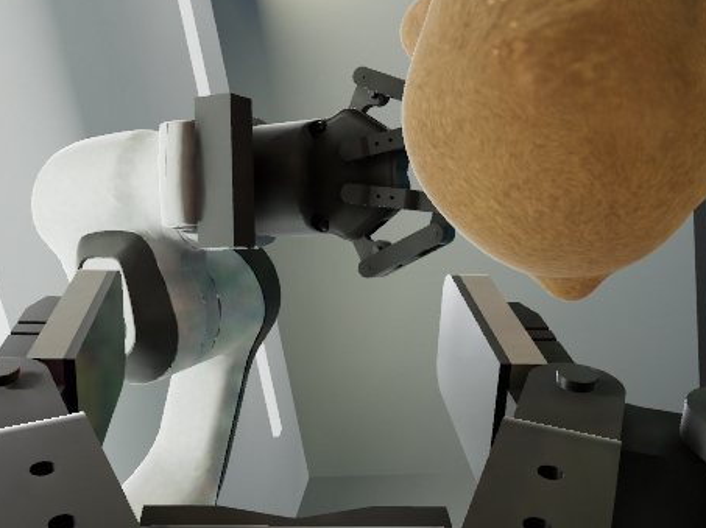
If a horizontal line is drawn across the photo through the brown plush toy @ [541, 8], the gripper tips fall below it.
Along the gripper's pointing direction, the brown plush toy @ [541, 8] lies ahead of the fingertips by 7.7 inches.
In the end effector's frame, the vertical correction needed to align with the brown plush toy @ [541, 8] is 1.5 inches up.
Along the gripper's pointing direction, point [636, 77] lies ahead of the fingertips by 7.1 inches.
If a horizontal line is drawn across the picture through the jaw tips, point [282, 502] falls below it.
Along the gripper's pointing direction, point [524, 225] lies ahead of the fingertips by 7.4 inches.
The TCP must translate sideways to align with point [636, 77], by 5.1 inches to the right.
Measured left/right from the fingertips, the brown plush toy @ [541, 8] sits 3.9 inches to the right.
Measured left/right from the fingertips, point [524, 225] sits 3.8 inches to the right.
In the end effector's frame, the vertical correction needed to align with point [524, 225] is 1.7 inches down.
